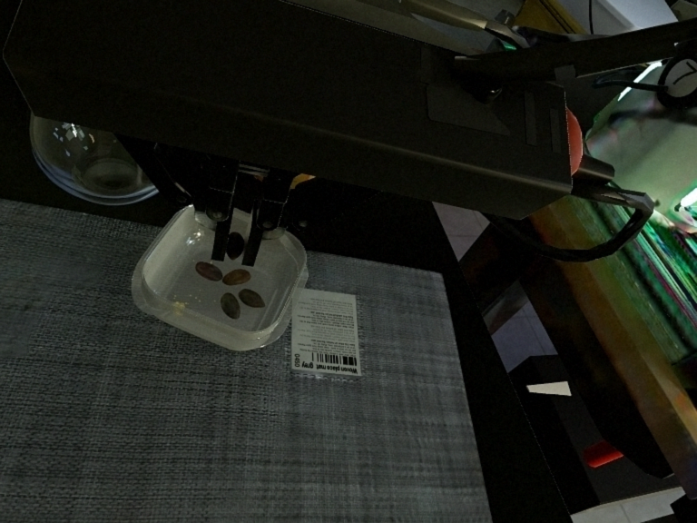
Is the spot at pixel column 427, row 124 more remote from the camera than the almond at column 230, row 307?
(1) No
(2) Yes
Answer: (1)
What's the depth to the spot at pixel column 177, row 8?
(1) 107 mm
(2) 201 mm
(3) 379 mm
Answer: (1)
Tell me the distance from the camera to the spot at pixel column 505, row 298.
(1) 1972 mm
(2) 628 mm
(3) 1113 mm
Answer: (2)
Quick one: how much further out is the spot at pixel column 497, row 460 than the spot at pixel column 197, row 498?
(1) 70 mm
(2) 9 mm
(3) 36 mm
(4) 18 mm
Answer: (1)
Tell me the depth offset from the spot at pixel column 248, row 93 to the spot at pixel column 22, row 355.
(1) 150 mm
(2) 325 mm
(3) 70 mm
(4) 701 mm
Answer: (1)
What's the distance between the spot at pixel column 497, row 460 and the almond at column 230, row 307?
(1) 97 mm
(2) 193 mm
Answer: (2)
What's the distance between the spot at pixel column 197, row 498 and the spot at pixel column 177, row 8?
(1) 222 mm
(2) 451 mm
Answer: (1)
